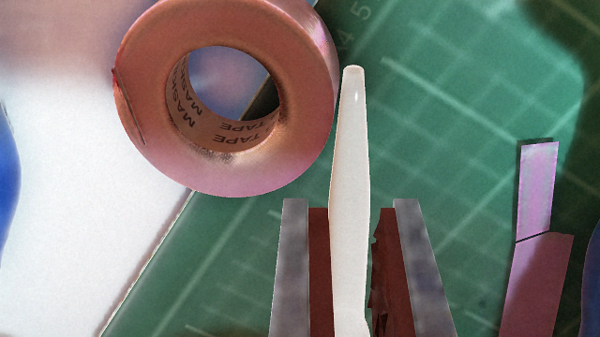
(1) Determine whether the pink tape strip is positioned to the right of the gripper in the frame.
Solution: Yes.
(2) What left-right shift would put the TCP in line with the pink tape roll in centimeters?
Solution: left: 2.3
(3) From the fingertips, how far forward (along the gripper axis) is the pink tape strip in centimeters? Leave out the unit.
Solution: 4.1
